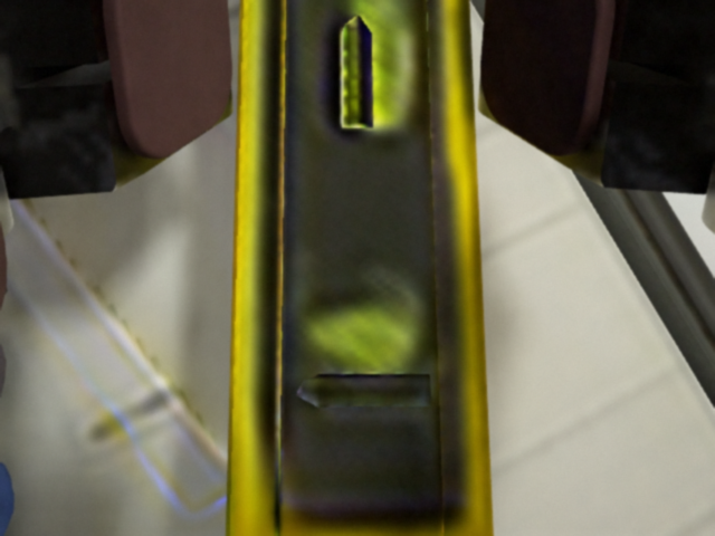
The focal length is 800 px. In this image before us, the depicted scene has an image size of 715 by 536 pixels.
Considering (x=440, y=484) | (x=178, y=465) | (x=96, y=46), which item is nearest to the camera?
(x=96, y=46)

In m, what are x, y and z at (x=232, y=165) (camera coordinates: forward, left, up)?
(0.204, 0.032, 0.026)

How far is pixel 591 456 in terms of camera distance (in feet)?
0.64

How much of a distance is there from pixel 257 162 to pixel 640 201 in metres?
0.12

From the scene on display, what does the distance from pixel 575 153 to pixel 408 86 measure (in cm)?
3.4

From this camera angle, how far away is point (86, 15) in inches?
3.92

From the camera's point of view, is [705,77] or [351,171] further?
[351,171]

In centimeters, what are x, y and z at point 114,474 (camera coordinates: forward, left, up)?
(18.8, 5.7, -4.8)

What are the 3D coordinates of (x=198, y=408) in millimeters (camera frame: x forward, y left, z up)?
(191, 38, -34)

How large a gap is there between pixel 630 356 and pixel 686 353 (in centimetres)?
1.9

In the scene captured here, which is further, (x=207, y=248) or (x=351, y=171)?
(x=207, y=248)

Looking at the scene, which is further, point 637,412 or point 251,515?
point 637,412

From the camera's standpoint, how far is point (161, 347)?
0.19 meters

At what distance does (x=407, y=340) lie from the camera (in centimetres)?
12.7

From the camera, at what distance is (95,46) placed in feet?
0.33

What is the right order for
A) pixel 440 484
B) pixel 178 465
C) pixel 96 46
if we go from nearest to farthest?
pixel 96 46, pixel 440 484, pixel 178 465

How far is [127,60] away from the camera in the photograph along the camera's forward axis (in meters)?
0.10

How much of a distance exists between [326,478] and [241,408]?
17 mm

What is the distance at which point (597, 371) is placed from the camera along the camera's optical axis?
19.9 cm

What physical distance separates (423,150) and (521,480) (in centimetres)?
9.6

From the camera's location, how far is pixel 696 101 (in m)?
0.10

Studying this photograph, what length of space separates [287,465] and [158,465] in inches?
3.05

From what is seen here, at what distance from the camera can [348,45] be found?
0.452 ft
